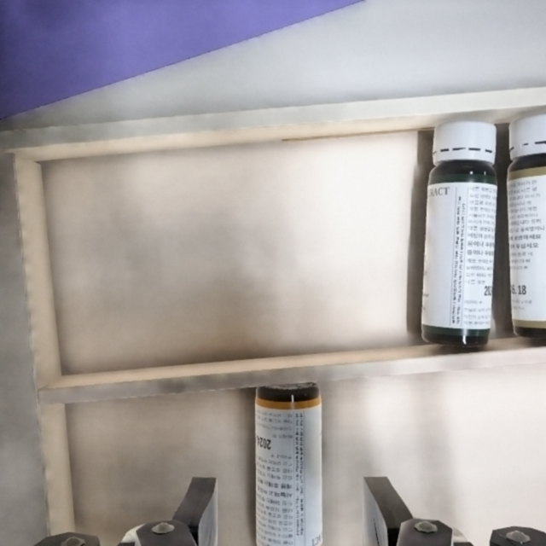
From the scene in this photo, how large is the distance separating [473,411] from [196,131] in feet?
0.480

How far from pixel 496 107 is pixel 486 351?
0.083m

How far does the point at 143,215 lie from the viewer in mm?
228

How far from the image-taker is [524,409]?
229 mm

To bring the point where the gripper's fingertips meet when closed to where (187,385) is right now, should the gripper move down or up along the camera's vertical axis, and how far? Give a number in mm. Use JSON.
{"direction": "up", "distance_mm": 32}

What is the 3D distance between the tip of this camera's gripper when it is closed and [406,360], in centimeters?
6.3

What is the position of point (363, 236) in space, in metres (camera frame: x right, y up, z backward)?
(0.035, 0.014, -0.228)

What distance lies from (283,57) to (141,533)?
0.174 m

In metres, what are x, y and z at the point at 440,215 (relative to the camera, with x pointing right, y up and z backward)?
(0.058, 0.020, -0.208)

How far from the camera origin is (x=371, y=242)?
0.228m

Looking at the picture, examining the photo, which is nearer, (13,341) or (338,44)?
(13,341)

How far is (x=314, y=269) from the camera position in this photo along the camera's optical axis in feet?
0.750

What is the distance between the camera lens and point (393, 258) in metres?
0.229

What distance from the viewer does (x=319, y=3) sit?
0.227 meters

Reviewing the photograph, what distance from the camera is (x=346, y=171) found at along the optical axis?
22.8 cm

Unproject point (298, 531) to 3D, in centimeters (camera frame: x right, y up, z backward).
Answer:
(0.9, -8.8, -20.5)

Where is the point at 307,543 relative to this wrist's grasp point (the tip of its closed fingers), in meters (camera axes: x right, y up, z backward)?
(0.007, -0.022, -0.026)

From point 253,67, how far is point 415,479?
0.556 ft

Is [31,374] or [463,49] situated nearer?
[31,374]

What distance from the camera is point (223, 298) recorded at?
229 mm

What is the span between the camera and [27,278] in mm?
206

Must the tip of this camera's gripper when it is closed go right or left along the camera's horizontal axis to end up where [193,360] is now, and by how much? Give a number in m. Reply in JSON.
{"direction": "left", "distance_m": 0.036}

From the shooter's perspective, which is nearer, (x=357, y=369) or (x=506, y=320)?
(x=357, y=369)

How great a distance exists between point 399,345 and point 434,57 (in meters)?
0.111

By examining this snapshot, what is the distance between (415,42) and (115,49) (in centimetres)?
11.4
